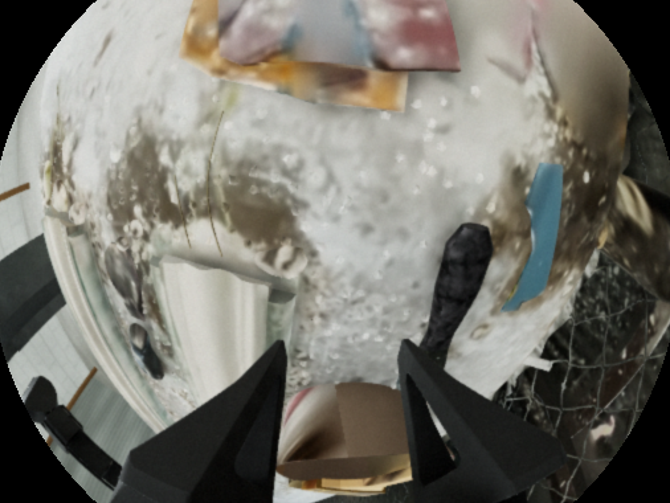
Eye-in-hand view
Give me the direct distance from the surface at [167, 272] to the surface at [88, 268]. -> 12.7 cm.
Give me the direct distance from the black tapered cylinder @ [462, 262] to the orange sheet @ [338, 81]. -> 11.3 cm.
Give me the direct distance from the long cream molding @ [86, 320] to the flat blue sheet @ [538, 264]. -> 47.1 cm.
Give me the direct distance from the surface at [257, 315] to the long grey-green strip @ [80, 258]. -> 19.4 cm.
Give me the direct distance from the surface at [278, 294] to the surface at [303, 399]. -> 11.7 cm.
